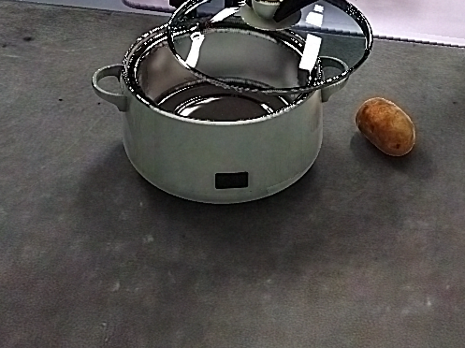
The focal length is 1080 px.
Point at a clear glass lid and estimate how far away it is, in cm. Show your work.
Position in the image: (337, 35)
Opposite edges: (166, 37), (373, 37)
Size in pixels = 373 - 166 = 207 px
Actual size: about 23.5 cm
Depth = focal length * actual size / size in pixels = 1080 * 23.5 / 207 = 122.6 cm
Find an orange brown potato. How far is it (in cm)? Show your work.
Position in the image: (392, 133)
Opposite edges: (362, 104), (411, 148)
Size in pixels = sqrt((411 - 362)^2 + (148 - 104)^2) = 66 px
Actual size: about 8.8 cm
Depth = focal length * actual size / size in pixels = 1080 * 8.8 / 66 = 144.0 cm
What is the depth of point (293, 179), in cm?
128.9
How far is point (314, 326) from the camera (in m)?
1.14
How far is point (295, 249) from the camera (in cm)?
123.6
